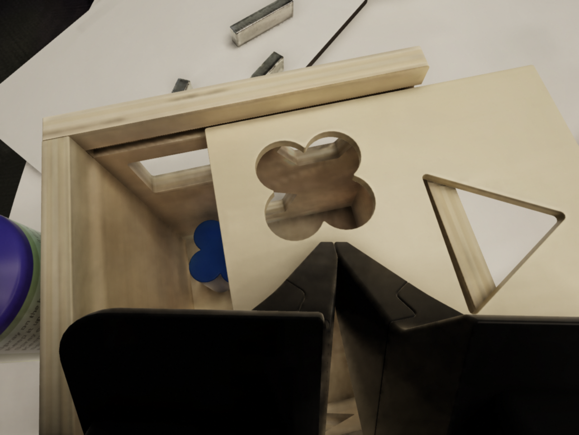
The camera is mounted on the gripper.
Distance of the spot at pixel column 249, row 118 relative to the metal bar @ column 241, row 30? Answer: 0.193 m.
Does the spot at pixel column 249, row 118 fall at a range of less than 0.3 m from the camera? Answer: Yes.
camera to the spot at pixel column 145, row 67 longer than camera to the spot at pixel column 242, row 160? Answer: Yes.
